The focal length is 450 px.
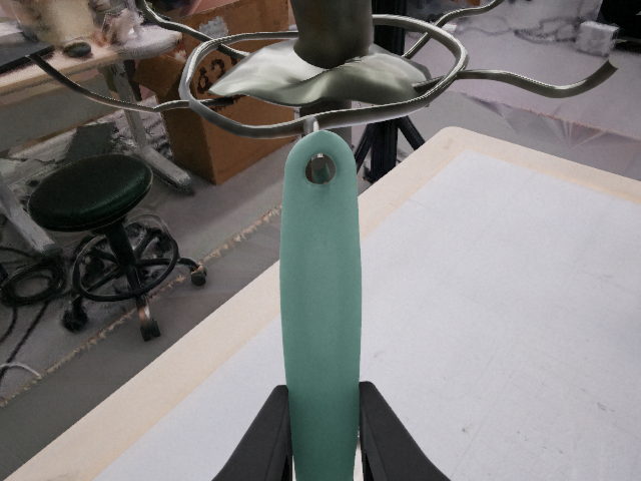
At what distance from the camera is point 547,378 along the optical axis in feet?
1.63

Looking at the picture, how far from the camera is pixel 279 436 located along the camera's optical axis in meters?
0.08

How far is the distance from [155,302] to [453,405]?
3.837ft

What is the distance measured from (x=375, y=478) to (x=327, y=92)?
0.09 metres

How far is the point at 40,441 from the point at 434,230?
108.1 centimetres

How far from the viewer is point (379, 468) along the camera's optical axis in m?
0.07

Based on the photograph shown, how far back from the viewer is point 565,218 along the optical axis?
69.6 centimetres

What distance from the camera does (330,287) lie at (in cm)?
9.4

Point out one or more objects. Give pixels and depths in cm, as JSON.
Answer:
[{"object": "stool", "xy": [118, 190], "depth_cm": 116.8}, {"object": "green handled beige spatula", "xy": [325, 365], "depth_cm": 9.8}, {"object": "steel utensil stand", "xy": [344, 36], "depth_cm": 13.0}]

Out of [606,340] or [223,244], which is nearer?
[606,340]

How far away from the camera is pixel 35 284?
4.990 feet

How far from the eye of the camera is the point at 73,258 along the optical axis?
1.61 metres

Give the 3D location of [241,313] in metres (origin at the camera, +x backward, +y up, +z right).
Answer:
(-0.609, -0.098, -0.106)

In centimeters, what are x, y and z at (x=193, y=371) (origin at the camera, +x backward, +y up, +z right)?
(-54.5, -15.8, -15.3)

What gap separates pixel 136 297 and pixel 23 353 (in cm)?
37.9

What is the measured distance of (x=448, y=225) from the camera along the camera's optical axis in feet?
2.28

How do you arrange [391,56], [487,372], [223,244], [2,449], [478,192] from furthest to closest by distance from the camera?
[223,244]
[2,449]
[478,192]
[487,372]
[391,56]

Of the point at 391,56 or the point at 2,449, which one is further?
the point at 2,449
